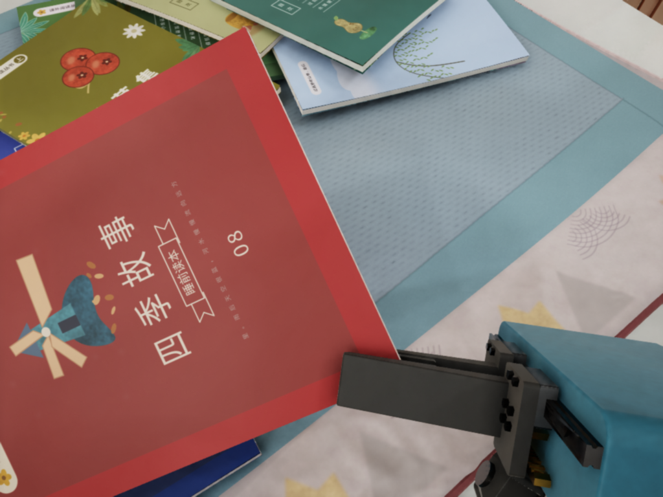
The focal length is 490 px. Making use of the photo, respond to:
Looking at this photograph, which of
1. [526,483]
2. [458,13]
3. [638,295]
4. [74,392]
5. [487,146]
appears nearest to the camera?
[526,483]

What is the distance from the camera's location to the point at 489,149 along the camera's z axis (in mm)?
430

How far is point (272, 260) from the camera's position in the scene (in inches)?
8.80

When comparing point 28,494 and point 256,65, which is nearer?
point 256,65

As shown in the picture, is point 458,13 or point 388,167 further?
point 458,13

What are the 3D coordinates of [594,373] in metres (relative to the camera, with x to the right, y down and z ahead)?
(0.103, 0.049, 0.193)

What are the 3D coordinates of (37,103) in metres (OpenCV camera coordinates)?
(-0.251, -0.124, 0.421)

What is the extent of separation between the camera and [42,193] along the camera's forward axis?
23.3cm

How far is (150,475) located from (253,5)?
410 mm

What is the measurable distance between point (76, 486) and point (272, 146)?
0.628ft

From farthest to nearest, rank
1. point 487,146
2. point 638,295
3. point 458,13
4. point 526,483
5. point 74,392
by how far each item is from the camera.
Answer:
point 458,13 → point 487,146 → point 638,295 → point 74,392 → point 526,483

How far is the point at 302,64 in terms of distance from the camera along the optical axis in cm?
44.9

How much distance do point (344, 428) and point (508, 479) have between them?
0.134 metres

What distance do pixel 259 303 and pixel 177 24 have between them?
1.241 ft

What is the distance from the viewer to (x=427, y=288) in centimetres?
36.9

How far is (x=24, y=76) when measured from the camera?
1.434 ft

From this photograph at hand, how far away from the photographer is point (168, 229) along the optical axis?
228 millimetres

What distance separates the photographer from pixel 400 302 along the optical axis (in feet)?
1.192

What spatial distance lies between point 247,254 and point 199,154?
1.97 inches

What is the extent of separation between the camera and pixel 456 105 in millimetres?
455

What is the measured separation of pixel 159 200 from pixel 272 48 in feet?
0.940

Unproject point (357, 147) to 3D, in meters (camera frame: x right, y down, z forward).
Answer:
(0.022, -0.088, 0.433)

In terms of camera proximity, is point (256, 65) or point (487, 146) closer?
point (256, 65)
